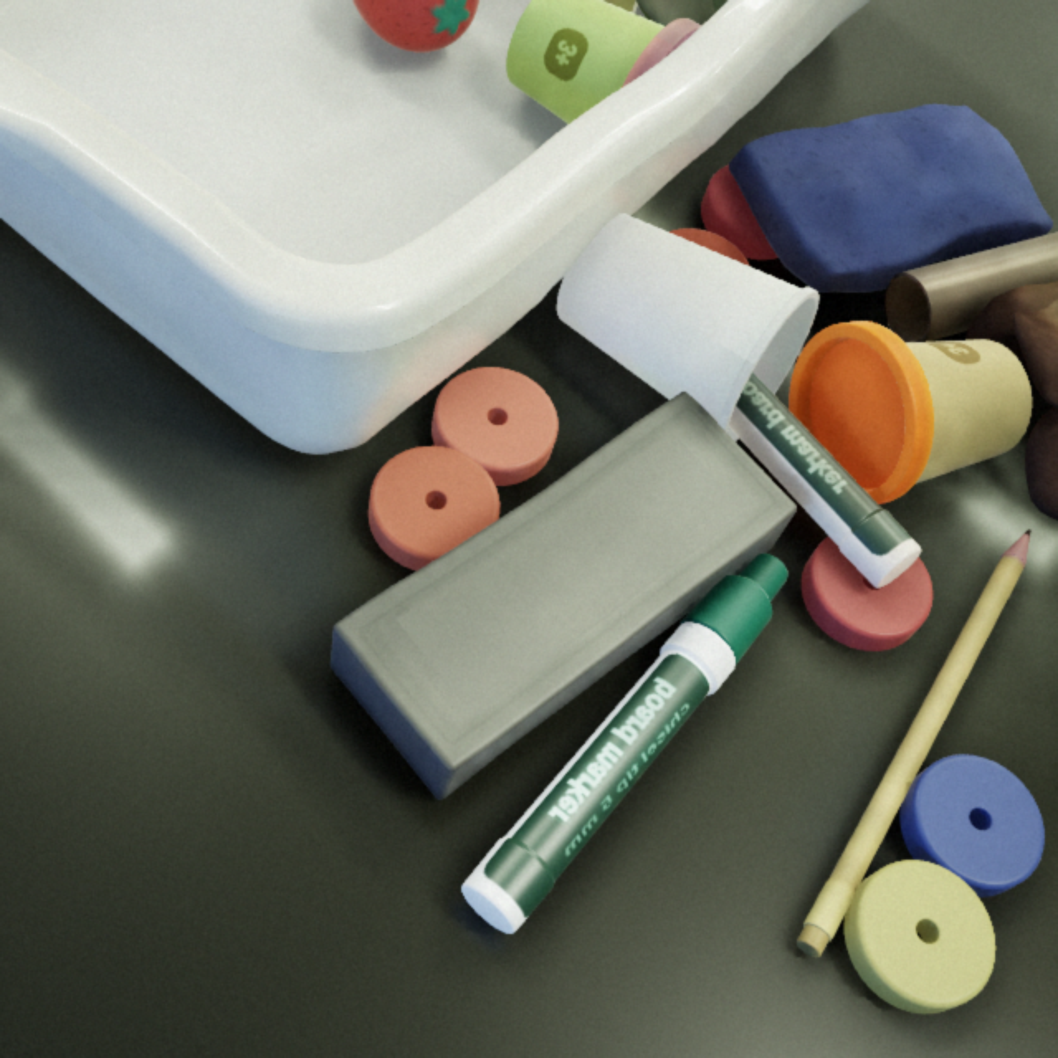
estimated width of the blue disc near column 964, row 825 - 3.7 cm.
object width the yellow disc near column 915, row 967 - 3.7 cm.
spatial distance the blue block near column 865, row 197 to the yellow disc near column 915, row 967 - 24.3 cm.
